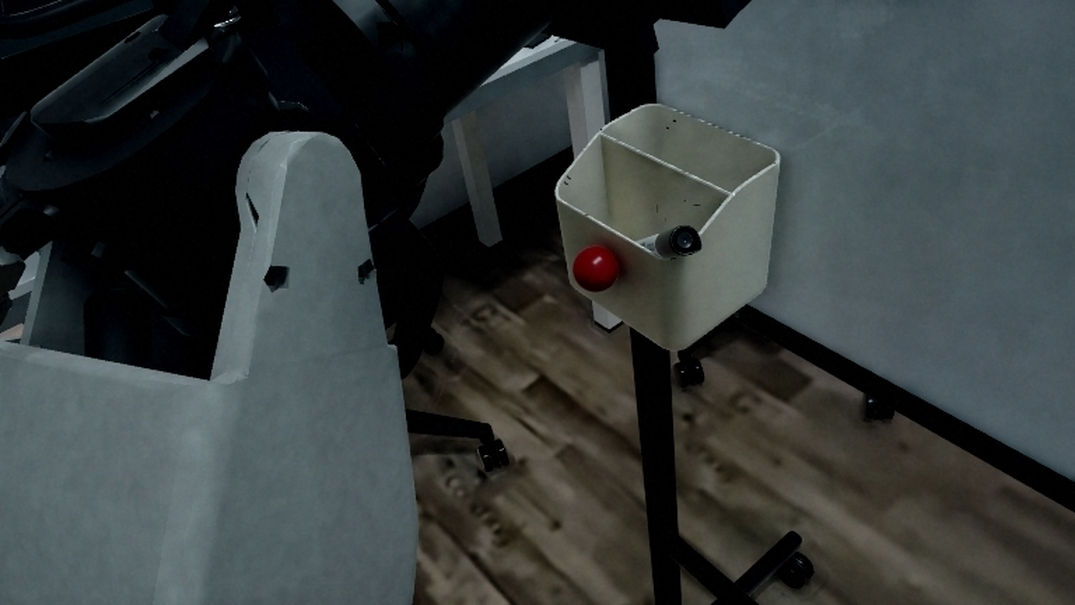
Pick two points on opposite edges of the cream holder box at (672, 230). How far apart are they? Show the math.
Actual size ≈ 15.5 cm
Edges: (557, 184), (768, 268)
Size in the image = √((768 − 557)² + (268 − 184)²) = 227 px
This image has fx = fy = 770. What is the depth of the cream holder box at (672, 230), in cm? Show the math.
Distance = focal length × actual size ÷ size in the image = 770 × 15.5 ÷ 227 = 52.6 cm
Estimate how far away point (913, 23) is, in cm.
37.3
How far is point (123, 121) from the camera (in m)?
0.173
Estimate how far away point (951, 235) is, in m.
0.415
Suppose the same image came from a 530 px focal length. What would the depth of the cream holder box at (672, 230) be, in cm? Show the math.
Distance = focal length × actual size ÷ size in the image = 530 × 15.5 ÷ 227 = 36.2 cm
